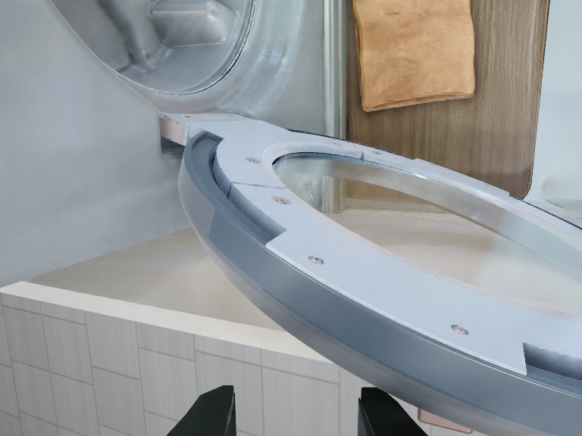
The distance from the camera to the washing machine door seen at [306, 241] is 0.13 m.
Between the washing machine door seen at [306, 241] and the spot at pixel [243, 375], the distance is 1.67 m.
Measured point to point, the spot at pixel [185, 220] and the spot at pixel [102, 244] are 0.06 m apart.
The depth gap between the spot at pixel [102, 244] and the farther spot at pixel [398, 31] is 0.21 m.
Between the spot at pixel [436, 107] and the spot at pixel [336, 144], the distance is 0.17 m.
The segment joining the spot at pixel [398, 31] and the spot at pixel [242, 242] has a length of 0.34 m.
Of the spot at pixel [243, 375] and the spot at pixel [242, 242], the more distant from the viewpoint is the spot at pixel [243, 375].
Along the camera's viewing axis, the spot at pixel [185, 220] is 0.24 m out.
